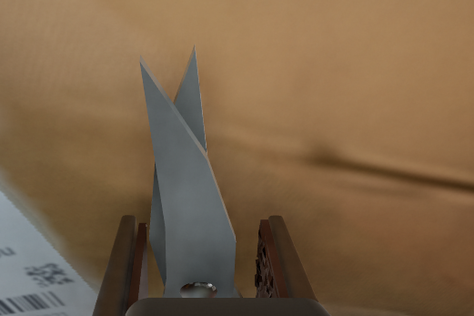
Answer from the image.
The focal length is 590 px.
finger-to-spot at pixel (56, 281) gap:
7cm.
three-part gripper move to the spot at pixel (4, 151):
Left 5cm, up 3cm and forward 1cm.
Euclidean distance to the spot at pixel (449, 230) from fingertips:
8cm.
